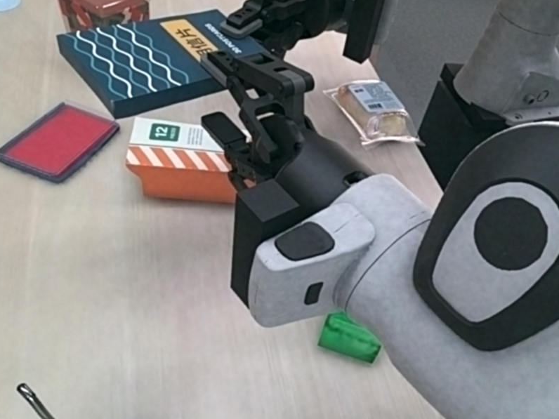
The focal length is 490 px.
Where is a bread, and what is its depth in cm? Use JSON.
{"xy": [364, 99], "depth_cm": 73.1}
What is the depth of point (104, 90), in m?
0.355
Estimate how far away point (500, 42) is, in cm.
78.0
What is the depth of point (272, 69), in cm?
31.8
